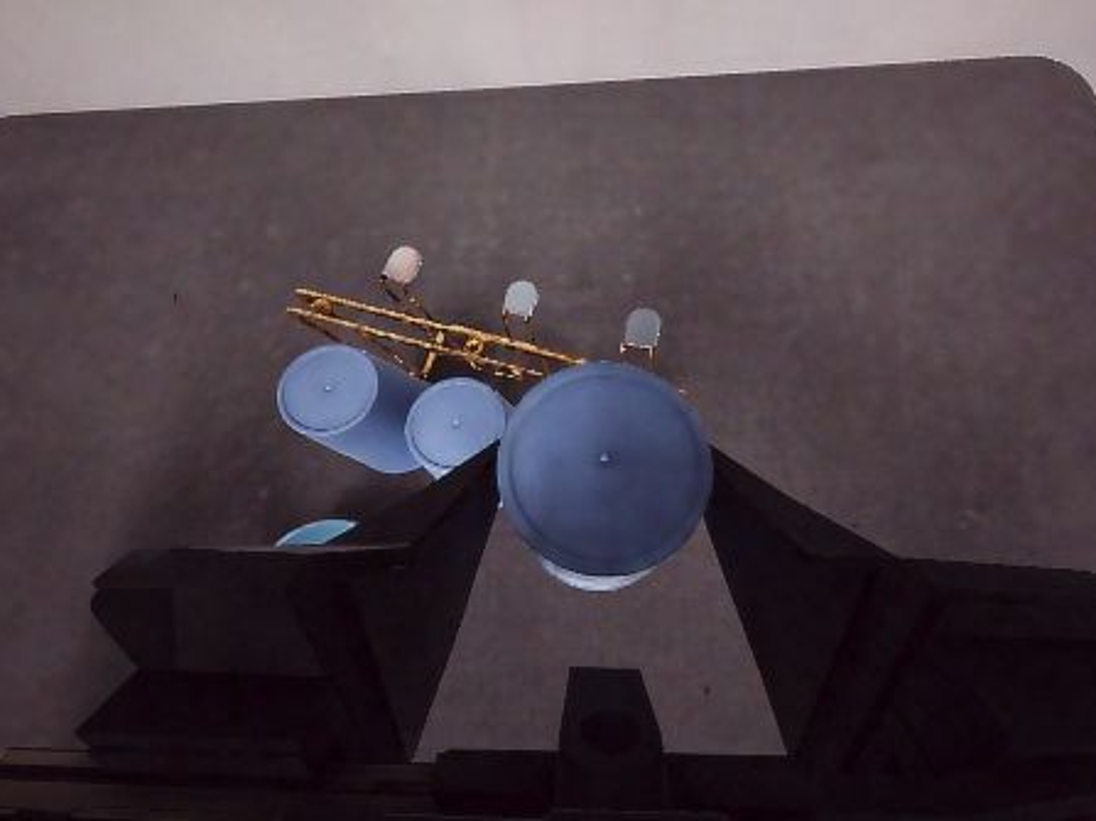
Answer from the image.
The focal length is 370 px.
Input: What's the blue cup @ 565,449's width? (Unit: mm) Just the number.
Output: 55
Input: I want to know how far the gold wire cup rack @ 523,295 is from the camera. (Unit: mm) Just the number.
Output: 234
